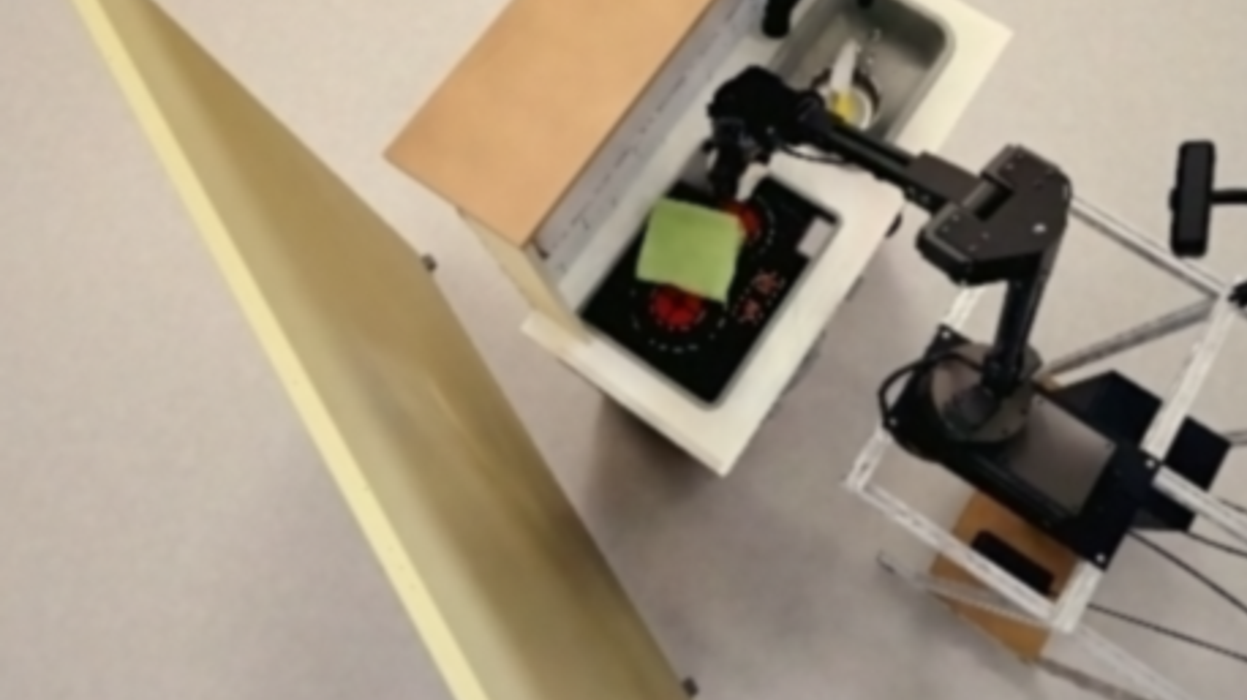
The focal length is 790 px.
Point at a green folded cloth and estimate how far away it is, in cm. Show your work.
Location: (684, 246)
Edges: (645, 234), (734, 260)
Apparent span = √((734 - 645)² + (260 - 234)²) = 93 px
True span ≈ 10.6 cm
Distance from the camera = focal length · true span / apparent span = 790 · 10.6 / 93 = 90.0 cm
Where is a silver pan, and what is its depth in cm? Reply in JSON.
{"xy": [869, 99], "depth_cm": 103.5}
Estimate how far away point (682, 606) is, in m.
1.47
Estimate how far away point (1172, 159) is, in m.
1.69
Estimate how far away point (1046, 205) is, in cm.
53.2
